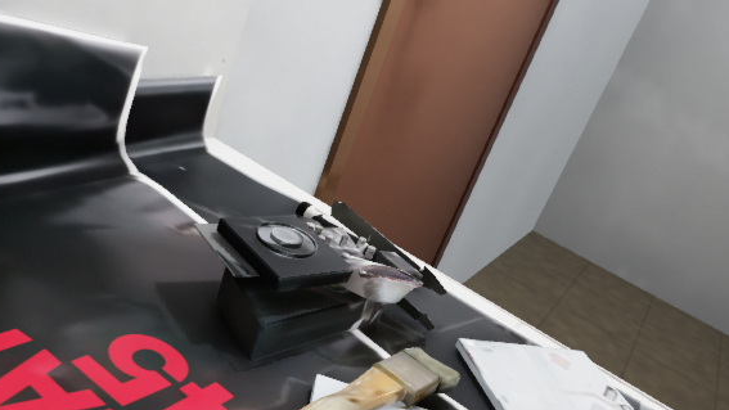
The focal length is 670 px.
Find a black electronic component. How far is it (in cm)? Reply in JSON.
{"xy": [264, 243], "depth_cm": 43.8}
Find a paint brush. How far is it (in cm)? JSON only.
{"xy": [406, 370], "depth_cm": 42.4}
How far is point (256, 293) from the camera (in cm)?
42.8
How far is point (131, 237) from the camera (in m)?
0.48
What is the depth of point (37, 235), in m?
0.44
